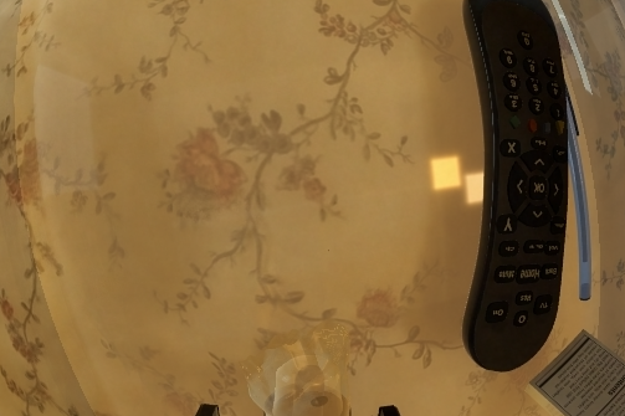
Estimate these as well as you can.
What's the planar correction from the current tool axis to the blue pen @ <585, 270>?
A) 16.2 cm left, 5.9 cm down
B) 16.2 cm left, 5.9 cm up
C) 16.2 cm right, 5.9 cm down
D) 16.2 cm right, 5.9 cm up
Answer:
D
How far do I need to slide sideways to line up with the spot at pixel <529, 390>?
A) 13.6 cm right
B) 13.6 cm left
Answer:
A
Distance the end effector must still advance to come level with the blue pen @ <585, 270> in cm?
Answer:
0.6 cm
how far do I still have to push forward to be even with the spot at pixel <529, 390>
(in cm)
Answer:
0.8 cm
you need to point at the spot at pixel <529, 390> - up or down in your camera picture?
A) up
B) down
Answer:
B
